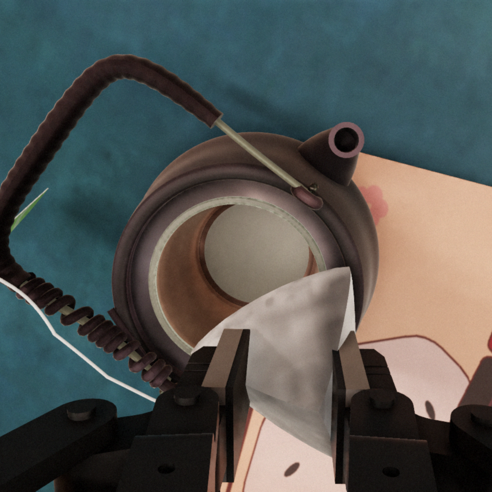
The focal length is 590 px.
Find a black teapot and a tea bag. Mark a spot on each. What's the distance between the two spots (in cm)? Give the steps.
Black teapot: at (331, 198), depth ≈ 18.3 cm
Tea bag: at (285, 396), depth ≈ 13.9 cm
Difference across the image ≈ 5.2 cm
Depth difference = 18.3 - 13.9 = 4.4 cm
Straight-line distance = √(difference across the image² + depth difference²) = √(5.2² + 4.4²) = 6.8 cm
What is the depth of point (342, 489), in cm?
27.1
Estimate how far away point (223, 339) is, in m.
0.145
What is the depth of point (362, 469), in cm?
8.3
